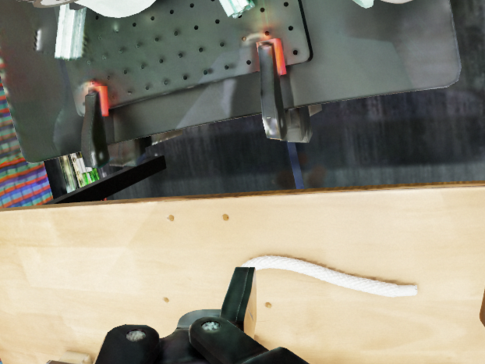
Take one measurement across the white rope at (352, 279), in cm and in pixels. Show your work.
True size ≈ 20.9 cm
Endpoints: (251, 259), (416, 293)
Size in the image = √((416 − 251)² + (293 − 259)²) = 168 px
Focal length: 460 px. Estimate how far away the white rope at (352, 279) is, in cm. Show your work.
Depth = focal length × true size ÷ size in the image = 460 × 20.9 ÷ 168 = 57.2 cm
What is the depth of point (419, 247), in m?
0.518
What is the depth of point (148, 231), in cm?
61.8
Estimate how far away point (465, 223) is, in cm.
49.3
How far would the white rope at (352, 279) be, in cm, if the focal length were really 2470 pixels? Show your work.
Depth = focal length × true size ÷ size in the image = 2470 × 20.9 ÷ 168 = 307.3 cm
